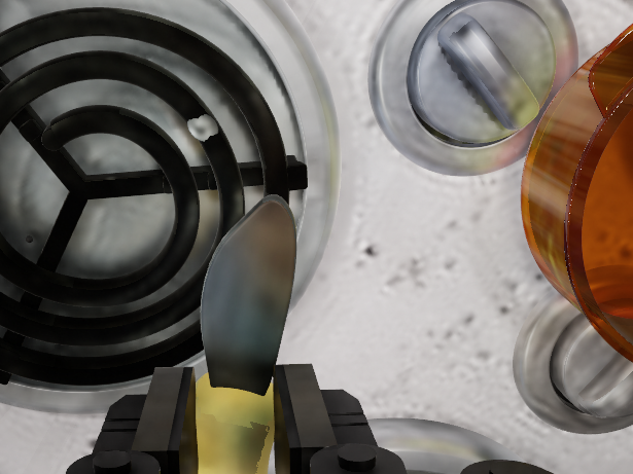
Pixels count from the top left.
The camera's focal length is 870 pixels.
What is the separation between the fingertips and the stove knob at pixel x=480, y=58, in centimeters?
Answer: approximately 11 cm
